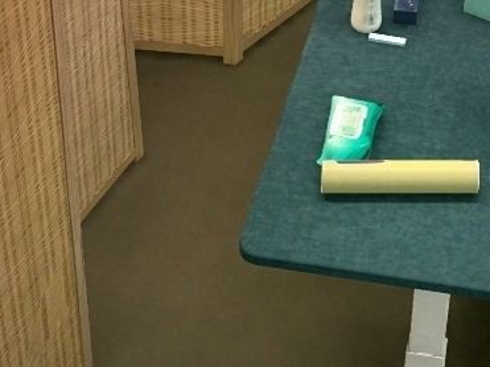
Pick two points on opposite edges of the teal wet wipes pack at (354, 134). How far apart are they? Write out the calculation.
Physical span ≈ 9.0 cm
Edges: (327, 128), (372, 138)
Apparent span = √((372 − 327)² + (138 − 128)²) = 46 px
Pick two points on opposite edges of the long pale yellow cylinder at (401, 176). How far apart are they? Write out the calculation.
Physical span ≈ 30.1 cm
Edges: (321, 176), (477, 176)
Apparent span = 477 − 321 = 156 px
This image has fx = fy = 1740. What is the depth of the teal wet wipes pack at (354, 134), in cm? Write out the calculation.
Distance = focal length × physical span / apparent span = 1740 × 9.0 / 46 = 340.4 cm
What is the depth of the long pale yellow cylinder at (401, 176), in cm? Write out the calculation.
Distance = focal length × physical span / apparent span = 1740 × 30.1 / 156 = 335.7 cm
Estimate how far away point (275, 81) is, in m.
4.751
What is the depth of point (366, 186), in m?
3.337
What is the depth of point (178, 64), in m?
4.772
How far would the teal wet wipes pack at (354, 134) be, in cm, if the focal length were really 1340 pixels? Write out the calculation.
Distance = focal length × physical span / apparent span = 1340 × 9.0 / 46 = 262.2 cm
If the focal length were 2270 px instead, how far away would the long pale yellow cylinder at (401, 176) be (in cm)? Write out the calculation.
Distance = focal length × physical span / apparent span = 2270 × 30.1 / 156 = 438.0 cm
